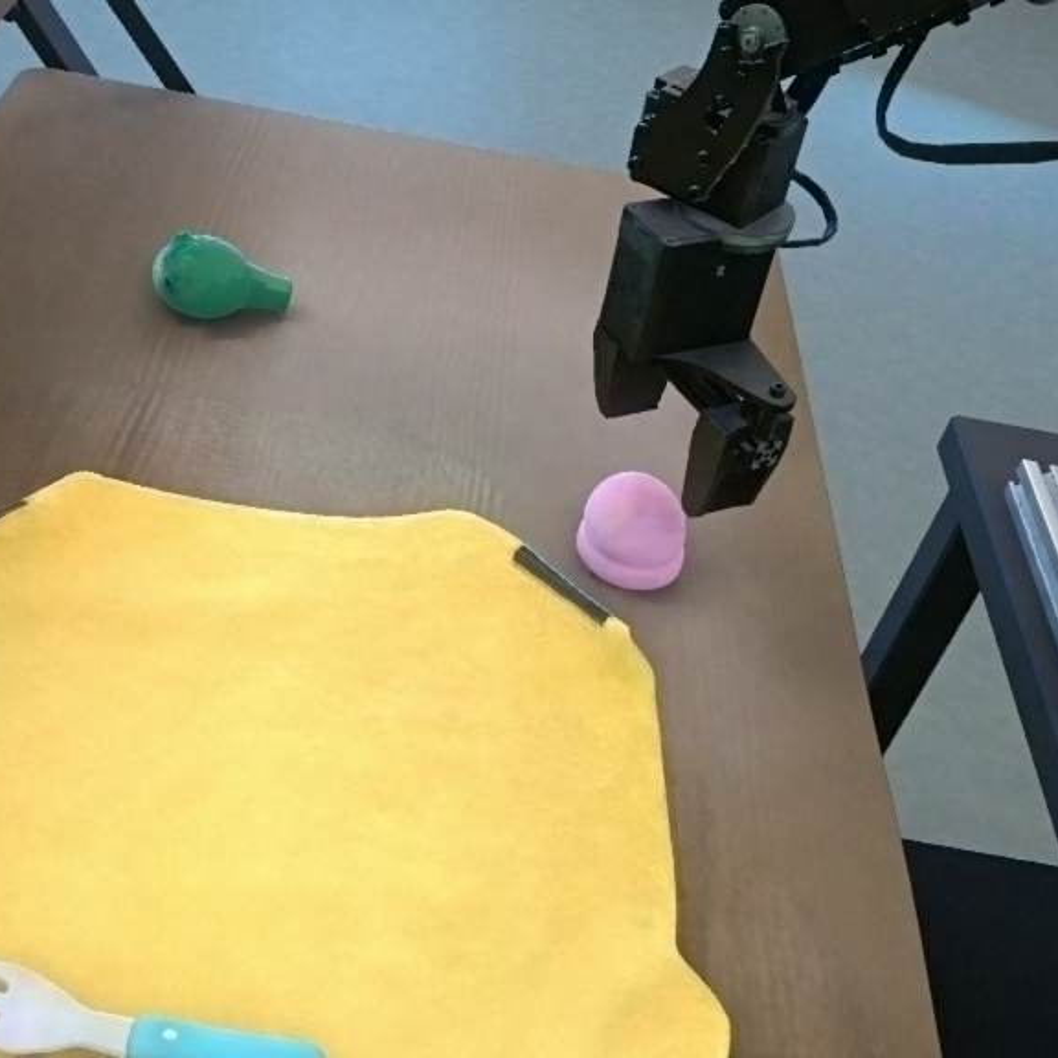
The distance of the pink rounded toy near (619, 548) from the fork near (52, 1012) is about 11 in.
